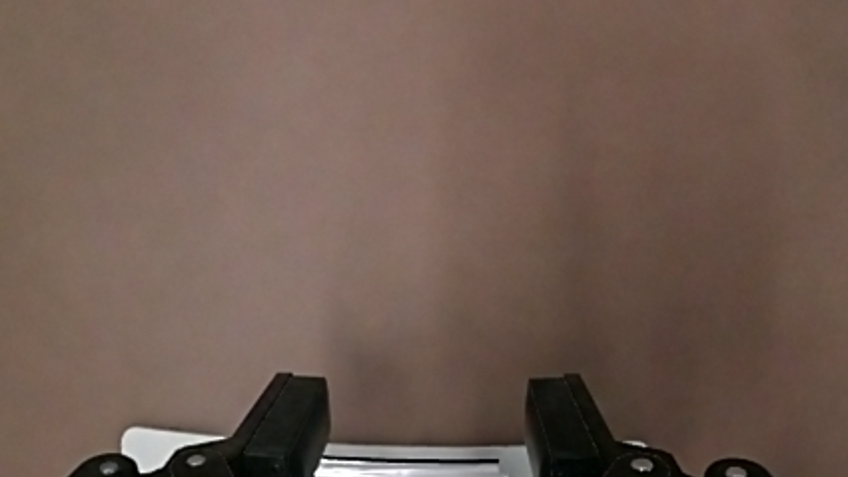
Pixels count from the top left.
Question: Along the approach vector, what's the offset from the TCP to point column 86, row 452 (m)? No need to be exact.
Answer: 0.03 metres

Question: how far is point column 86, row 452 off the gripper centerline, left or right (m)? No need to be exact.
Answer: left: 0.15 metres

Question: What vertical offset, in the gripper frame, lies between point column 86, row 452 and the gripper's approach axis (m)? No need to be exact.
Answer: down: 0.05 metres

